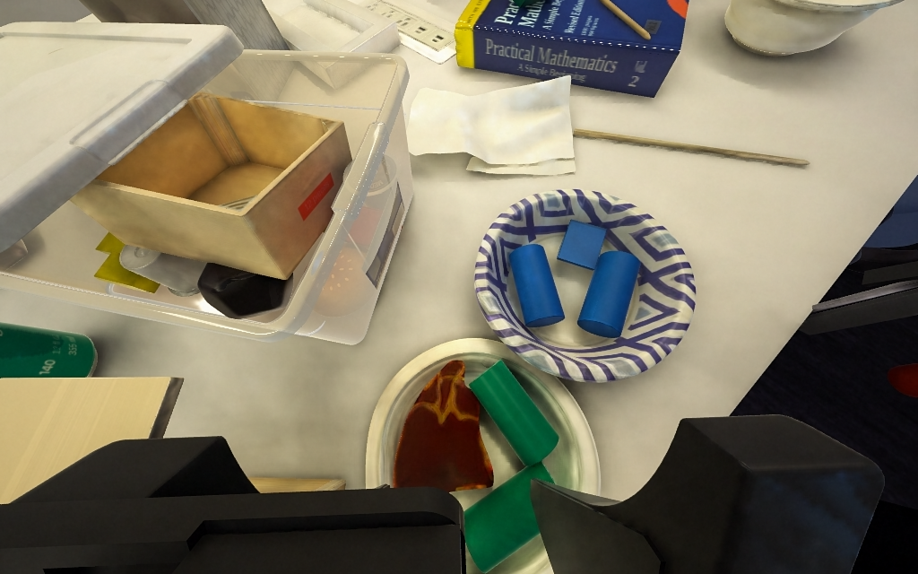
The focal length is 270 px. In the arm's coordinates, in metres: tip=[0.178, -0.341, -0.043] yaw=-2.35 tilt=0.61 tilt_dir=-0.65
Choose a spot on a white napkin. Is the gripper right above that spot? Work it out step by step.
White napkin: at (536, 141)
Where the gripper would land: (466, 467)
Gap right in the image ≈ 0.087 m
Gap up in the image ≈ 0.288 m
Image right, in the arm's axes = (cos(yaw), sin(yaw)) = (cos(-2.35), sin(-2.35)) = (-0.703, -0.711)
Image up, in the arm's axes = (-sin(yaw), cos(yaw)) = (0.711, -0.703)
Move = gap right × image right + gap up × image up = 0.087 × (-0.703, -0.711) + 0.288 × (0.711, -0.703) = (0.144, -0.264) m
New position = tip + move = (0.178, -0.341) + (0.144, -0.264) = (0.322, -0.605) m
Length of the move = √(0.144² + (-0.264)²) = 0.301 m
Lined up (within 0.02 m)? 0.301 ≥ 0.02, so no
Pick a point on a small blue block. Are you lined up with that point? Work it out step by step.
Small blue block: at (584, 247)
Where the gripper would land: (466, 467)
Gap right in the image ≈ 0.103 m
Gap up in the image ≈ 0.151 m
Image right, in the arm's axes = (cos(yaw), sin(yaw)) = (cos(-2.35), sin(-2.35)) = (-0.703, -0.711)
Image up, in the arm's axes = (-sin(yaw), cos(yaw)) = (0.711, -0.703)
Move = gap right × image right + gap up × image up = 0.103 × (-0.703, -0.711) + 0.151 × (0.711, -0.703) = (0.035, -0.179) m
New position = tip + move = (0.178, -0.341) + (0.035, -0.179) = (0.213, -0.520) m
Length of the move = √(0.035² + (-0.179)²) = 0.182 m
Lined up (within 0.02 m)? 0.182 ≥ 0.02, so no
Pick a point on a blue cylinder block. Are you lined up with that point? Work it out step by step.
Blue cylinder block: at (543, 302)
Where the gripper would land: (466, 467)
Gap right in the image ≈ 0.061 m
Gap up in the image ≈ 0.102 m
Image right, in the arm's axes = (cos(yaw), sin(yaw)) = (cos(-2.35), sin(-2.35)) = (-0.703, -0.711)
Image up, in the arm's axes = (-sin(yaw), cos(yaw)) = (0.711, -0.703)
Move = gap right × image right + gap up × image up = 0.061 × (-0.703, -0.711) + 0.102 × (0.711, -0.703) = (0.030, -0.115) m
New position = tip + move = (0.178, -0.341) + (0.030, -0.115) = (0.208, -0.456) m
Length of the move = √(0.030² + (-0.115)²) = 0.119 m
Lined up (within 0.02 m)? 0.119 ≥ 0.02, so no
